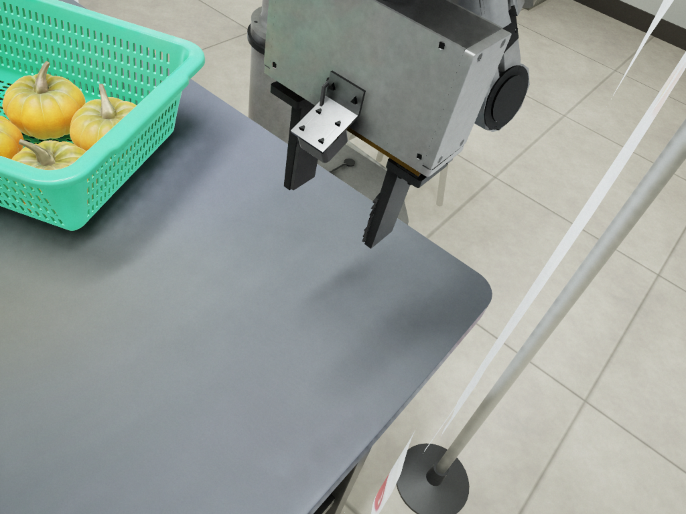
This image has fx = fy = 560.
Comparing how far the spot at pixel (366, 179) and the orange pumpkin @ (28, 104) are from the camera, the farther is the spot at pixel (366, 179).
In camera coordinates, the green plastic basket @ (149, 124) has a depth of 22.9 inches.
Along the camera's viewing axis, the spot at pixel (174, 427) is 17.1 inches out.
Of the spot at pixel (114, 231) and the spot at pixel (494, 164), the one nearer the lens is the spot at pixel (114, 231).
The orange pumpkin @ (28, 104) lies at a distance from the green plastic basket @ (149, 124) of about 5.0 inches.
